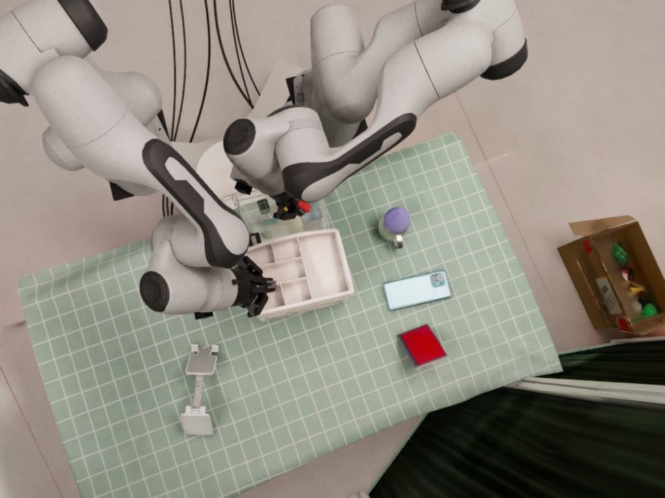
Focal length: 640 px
The purple ball seen at [398, 225] is at a depth of 1.54 m.
The additional distance from the camera to the open carton seen at [615, 294], beyond the red box seen at [433, 364], is 0.62 m.
The picture puts the smartphone seen at [402, 293] at a depth of 1.61 m.
The spot at [425, 45] is at a depth of 1.07 m.
The segment joining the open carton seen at [615, 294] and the smartphone seen at [402, 293] has a length of 0.93 m.
The spot at [497, 413] is at a depth of 1.62 m.
The depth of the spot at [571, 351] is 2.29 m.
The range from the camera to the spot at [173, 310] is 1.10 m.
